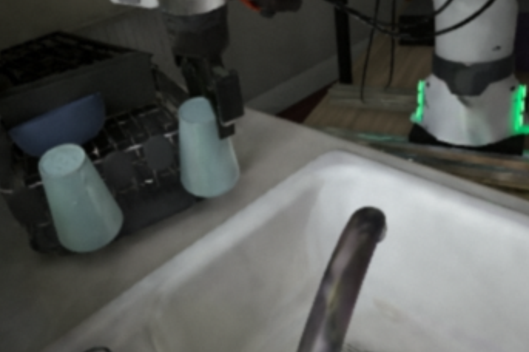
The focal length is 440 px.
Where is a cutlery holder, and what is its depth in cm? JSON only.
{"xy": [31, 101], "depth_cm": 83.4}
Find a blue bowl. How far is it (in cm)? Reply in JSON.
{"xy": [82, 125], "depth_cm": 73.3}
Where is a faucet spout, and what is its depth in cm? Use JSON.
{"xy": [355, 247], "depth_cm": 33.5}
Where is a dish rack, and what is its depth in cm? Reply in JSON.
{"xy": [156, 153], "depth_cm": 61.4}
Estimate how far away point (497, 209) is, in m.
0.53
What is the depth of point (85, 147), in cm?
87.6
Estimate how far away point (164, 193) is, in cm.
68.4
